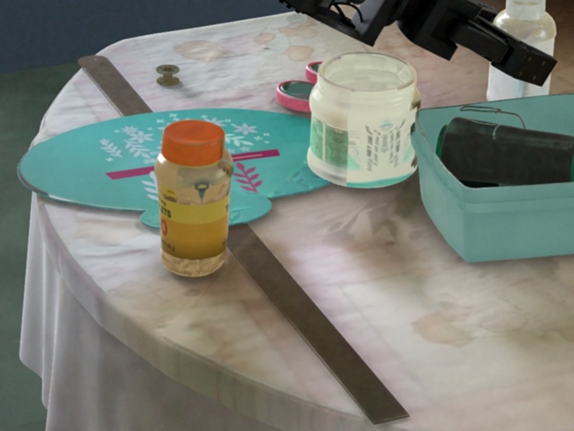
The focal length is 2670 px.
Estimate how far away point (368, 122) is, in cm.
211.0
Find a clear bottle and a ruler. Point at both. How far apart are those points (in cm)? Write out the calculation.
Clear bottle: pixel (191, 196), depth ≈ 196.2 cm
Ruler: pixel (305, 322), depth ≈ 193.9 cm
Difference in the image plane ≈ 12.4 cm
Depth difference = 196.2 - 193.9 = 2.3 cm
Distance = √(difference in the image plane² + depth difference²) = √(12.4² + 2.3²) = 12.6 cm
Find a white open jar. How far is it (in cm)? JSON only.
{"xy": [368, 152], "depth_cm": 212.5}
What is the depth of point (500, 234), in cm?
202.2
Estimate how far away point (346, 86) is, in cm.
218.8
